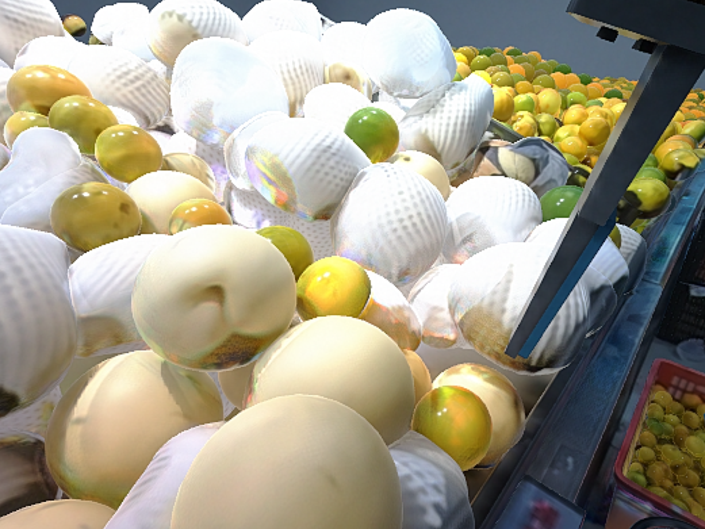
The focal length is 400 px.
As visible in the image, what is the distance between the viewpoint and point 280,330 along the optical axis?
230 mm

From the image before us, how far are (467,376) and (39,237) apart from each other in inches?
10.85

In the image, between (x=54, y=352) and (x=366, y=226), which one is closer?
(x=54, y=352)

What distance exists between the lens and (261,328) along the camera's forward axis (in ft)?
0.707

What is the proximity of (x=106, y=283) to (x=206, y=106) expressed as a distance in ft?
0.609

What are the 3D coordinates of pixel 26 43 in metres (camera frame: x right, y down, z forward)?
(-0.372, -0.256, 0.513)

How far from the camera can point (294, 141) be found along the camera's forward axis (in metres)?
0.304

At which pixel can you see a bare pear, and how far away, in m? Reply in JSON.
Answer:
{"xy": [217, 290], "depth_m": 0.202}

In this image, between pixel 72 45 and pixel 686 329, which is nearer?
pixel 72 45

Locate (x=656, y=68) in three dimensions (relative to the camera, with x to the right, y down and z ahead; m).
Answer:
(0.055, -0.036, 0.066)

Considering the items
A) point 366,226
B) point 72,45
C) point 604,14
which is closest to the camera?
point 604,14

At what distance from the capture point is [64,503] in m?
0.198

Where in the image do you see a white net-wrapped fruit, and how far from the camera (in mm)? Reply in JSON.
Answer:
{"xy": [295, 179], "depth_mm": 300}

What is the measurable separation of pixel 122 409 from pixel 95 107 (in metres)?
0.276

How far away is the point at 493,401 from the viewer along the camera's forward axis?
25.8 centimetres

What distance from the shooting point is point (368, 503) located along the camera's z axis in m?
0.129

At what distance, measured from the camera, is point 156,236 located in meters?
0.296

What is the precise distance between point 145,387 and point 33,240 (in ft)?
0.345

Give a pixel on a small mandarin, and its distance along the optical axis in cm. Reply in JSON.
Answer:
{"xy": [464, 414], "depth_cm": 21.3}

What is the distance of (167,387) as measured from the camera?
0.231m
